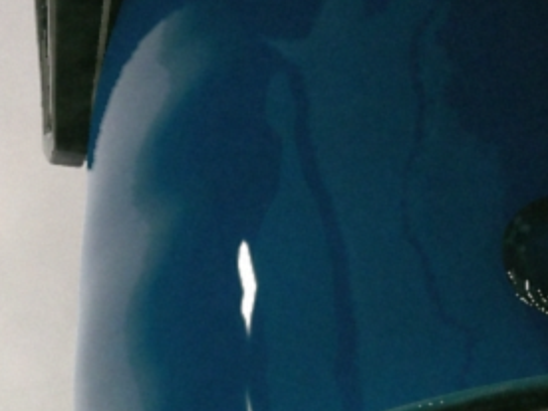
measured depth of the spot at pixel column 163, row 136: 6.0 in.
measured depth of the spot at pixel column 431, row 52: 5.5 in.
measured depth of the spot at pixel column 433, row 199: 5.1 in.
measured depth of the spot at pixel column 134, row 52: 6.6 in.
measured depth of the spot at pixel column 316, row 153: 5.4 in.
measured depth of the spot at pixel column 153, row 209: 5.8 in.
